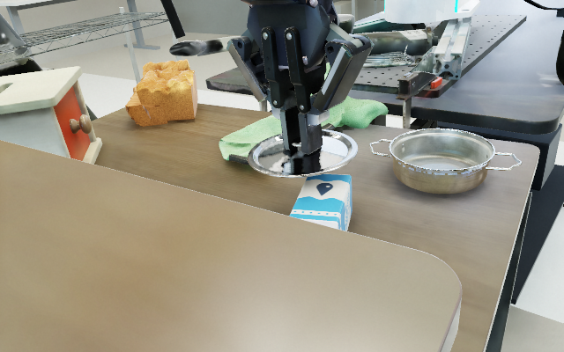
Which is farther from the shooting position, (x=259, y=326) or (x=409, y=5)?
(x=409, y=5)

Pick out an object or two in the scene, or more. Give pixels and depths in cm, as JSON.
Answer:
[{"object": "orange-brown block", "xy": [156, 104], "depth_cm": 66.6}, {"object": "silver pot lid", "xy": [285, 162], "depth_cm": 38.6}]

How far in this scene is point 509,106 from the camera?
0.591 m

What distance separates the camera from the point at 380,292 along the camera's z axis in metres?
0.142

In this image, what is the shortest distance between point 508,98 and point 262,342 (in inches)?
23.82

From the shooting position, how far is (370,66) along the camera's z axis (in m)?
0.777

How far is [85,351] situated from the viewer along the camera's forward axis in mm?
133

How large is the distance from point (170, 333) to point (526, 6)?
4.496 feet

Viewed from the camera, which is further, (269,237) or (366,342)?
(269,237)

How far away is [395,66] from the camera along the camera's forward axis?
773mm

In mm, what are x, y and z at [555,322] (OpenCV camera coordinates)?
(715, 384, 1176)

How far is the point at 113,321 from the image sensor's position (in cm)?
14.3

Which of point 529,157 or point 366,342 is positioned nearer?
point 366,342

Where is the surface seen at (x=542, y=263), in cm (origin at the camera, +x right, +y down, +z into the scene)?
(80.1, 27.0, 138.4)

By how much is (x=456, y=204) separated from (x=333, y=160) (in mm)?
125

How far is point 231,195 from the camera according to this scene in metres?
0.465

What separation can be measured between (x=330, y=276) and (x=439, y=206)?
289mm

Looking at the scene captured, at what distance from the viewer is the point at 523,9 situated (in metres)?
1.179
